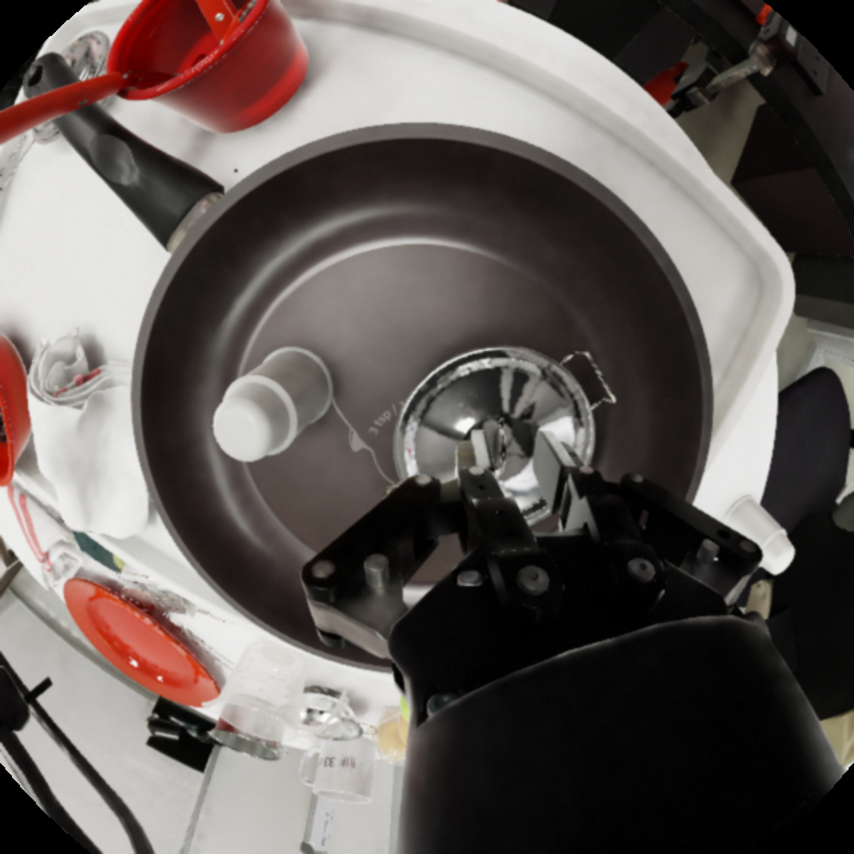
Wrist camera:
Input: Would a 10 millimetres advance of the TCP along its approach vector fall short of the point at [298, 64]? True or false?
Output: True.
Input: is the gripper right of the point at [312, 54]
True or false?
Output: True.
Input: What translation of the gripper, in its own frame, lands the fingertips on the white cloth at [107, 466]? Spell it out.
Output: Left two hundred eighty-three millimetres, then down thirty-four millimetres, then forward twenty-one millimetres.
Input: side-to-side offset of the point at [298, 64] from fingertips
Spell it out.
Output: Left one hundred eight millimetres.
Input: how to center the jaws on the point at [370, 503]? left or right, up or down, how much
Spell it out.
Output: Left seventy-five millimetres, then down fifty-eight millimetres.
